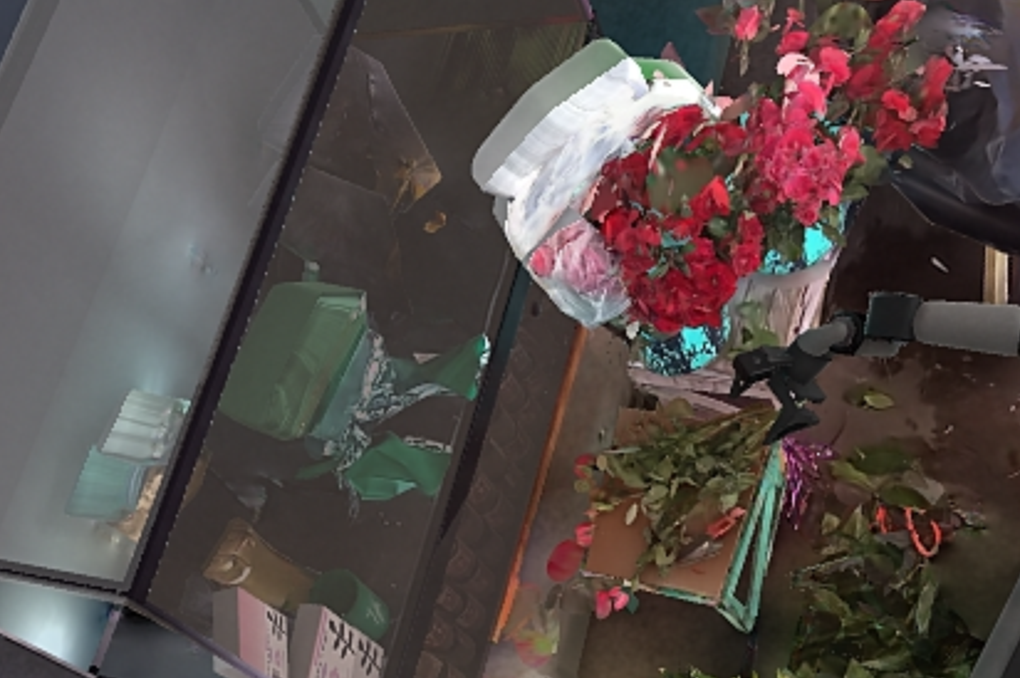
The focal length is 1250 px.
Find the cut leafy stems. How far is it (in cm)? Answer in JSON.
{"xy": [649, 461], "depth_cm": 186.5}
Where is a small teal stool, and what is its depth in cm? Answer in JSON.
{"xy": [716, 582], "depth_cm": 178.9}
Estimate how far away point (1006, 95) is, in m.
1.61
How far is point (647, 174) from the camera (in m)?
1.52
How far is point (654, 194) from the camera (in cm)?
153.2
